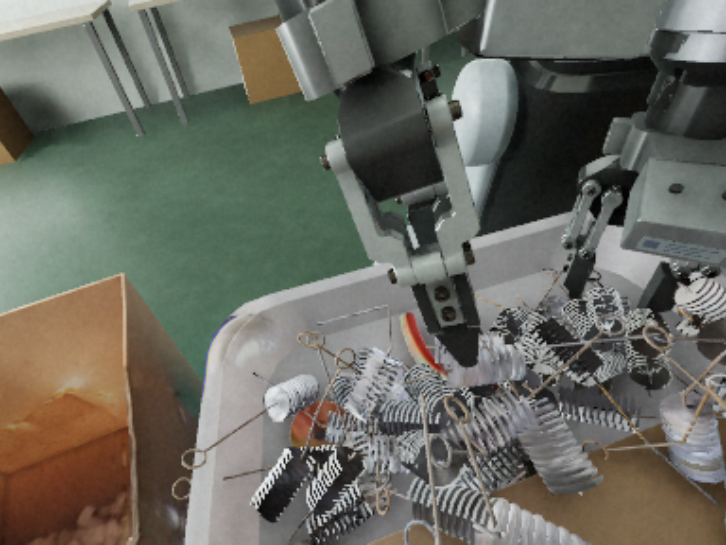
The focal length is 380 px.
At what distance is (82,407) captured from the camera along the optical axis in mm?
837

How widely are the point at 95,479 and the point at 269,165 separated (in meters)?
1.50

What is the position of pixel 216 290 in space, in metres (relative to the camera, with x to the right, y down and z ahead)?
(-0.524, 0.063, 1.287)

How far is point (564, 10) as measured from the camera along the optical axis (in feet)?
0.36

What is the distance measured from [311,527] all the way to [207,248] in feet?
4.57

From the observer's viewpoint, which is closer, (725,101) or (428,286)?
(428,286)

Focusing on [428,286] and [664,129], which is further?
[664,129]

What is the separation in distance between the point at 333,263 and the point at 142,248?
82.8cm

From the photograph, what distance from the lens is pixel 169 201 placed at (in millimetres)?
1737

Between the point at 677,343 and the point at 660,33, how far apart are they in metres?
0.22

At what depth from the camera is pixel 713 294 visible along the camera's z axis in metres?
0.26

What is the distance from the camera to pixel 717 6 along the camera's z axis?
0.19 metres

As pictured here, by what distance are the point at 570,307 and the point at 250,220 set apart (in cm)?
144.5

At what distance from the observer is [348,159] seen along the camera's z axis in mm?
111

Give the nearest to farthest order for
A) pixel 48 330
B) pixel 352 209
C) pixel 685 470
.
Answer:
pixel 352 209 < pixel 685 470 < pixel 48 330

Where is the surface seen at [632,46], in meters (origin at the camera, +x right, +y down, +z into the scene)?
(0.072, -0.061, 0.113)

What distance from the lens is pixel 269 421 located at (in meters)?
0.28

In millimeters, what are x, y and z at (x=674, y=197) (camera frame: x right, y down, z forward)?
(151, -37, 209)

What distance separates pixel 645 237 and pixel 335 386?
207 millimetres

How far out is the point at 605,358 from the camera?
280 mm

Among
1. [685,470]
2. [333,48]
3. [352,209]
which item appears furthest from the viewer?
[685,470]

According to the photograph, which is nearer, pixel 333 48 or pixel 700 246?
pixel 333 48

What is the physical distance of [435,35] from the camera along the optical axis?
0.11m
